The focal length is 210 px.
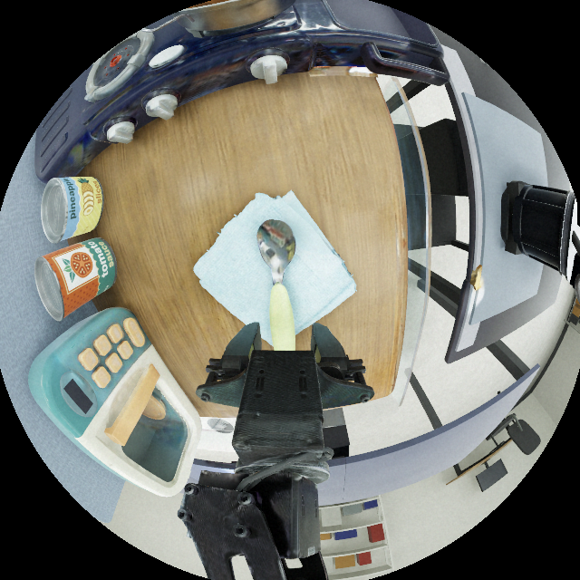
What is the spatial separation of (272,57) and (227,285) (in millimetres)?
194

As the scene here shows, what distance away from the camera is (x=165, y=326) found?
0.207 meters

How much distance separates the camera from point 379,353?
0.731 feet

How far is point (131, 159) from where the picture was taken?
13.3 centimetres

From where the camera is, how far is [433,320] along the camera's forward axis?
1014mm

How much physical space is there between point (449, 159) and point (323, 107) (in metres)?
0.349

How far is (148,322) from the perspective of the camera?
0.206 meters

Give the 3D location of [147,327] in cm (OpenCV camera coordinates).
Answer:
(-17.5, 4.6, 20.9)

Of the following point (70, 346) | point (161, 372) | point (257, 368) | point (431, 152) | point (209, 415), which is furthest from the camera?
point (431, 152)

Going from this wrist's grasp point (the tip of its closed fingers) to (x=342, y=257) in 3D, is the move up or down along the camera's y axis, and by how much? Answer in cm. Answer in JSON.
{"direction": "up", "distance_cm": 6.4}

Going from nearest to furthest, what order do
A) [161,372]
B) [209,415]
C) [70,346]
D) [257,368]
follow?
[257,368] → [70,346] → [161,372] → [209,415]

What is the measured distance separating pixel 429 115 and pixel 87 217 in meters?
1.234

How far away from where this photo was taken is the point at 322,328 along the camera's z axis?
0.495 feet

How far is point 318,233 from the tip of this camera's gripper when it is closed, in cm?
8.7

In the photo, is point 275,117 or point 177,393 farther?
point 177,393

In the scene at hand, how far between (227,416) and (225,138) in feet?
1.184

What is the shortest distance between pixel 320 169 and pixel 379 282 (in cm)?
11.6

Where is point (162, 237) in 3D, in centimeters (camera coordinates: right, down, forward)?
(-12.1, -5.0, 16.7)

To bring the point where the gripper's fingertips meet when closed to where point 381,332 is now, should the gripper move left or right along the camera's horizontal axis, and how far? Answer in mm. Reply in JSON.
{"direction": "right", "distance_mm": 103}

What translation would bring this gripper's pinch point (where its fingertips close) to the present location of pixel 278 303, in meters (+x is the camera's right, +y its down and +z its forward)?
(-0.006, -0.025, 0.008)

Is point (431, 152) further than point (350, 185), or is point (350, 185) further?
point (431, 152)

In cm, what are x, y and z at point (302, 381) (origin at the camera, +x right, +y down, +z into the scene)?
(0.5, 3.5, 7.3)

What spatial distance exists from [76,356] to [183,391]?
0.178m

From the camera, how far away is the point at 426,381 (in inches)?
48.89

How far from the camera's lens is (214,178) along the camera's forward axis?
0.486ft

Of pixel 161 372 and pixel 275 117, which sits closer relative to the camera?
pixel 275 117

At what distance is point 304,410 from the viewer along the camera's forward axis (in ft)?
0.199
